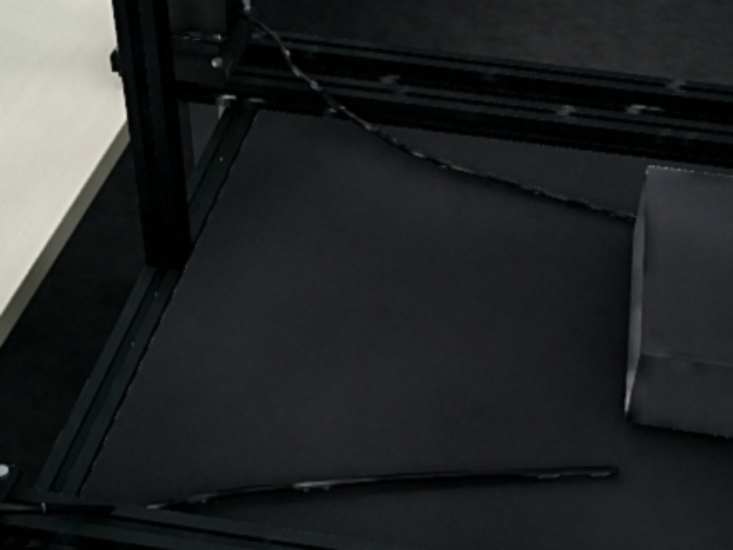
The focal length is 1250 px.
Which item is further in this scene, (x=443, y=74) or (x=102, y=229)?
(x=102, y=229)

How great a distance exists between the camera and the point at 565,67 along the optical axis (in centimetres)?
122.8

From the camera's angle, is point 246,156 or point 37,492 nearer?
point 37,492

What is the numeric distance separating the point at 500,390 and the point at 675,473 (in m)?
0.14

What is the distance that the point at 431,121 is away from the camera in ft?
3.89

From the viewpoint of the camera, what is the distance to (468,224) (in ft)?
3.52

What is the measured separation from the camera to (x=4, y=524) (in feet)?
2.60

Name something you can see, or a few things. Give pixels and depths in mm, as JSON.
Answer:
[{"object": "black cable", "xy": [571, 473], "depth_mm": 853}]

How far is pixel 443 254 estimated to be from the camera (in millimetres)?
1041

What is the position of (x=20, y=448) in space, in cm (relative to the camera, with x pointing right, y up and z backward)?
(-50.4, -25.4, -183.7)

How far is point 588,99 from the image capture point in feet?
4.01

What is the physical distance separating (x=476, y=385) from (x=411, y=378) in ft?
0.16

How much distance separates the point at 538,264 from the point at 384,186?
0.17 metres

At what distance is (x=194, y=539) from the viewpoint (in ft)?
2.59

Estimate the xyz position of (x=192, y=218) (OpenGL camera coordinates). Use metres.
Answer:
(-0.150, 0.049, -1.090)

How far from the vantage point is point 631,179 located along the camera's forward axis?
3.700ft

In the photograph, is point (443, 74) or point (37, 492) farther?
point (443, 74)

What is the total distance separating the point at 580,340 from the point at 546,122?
272mm
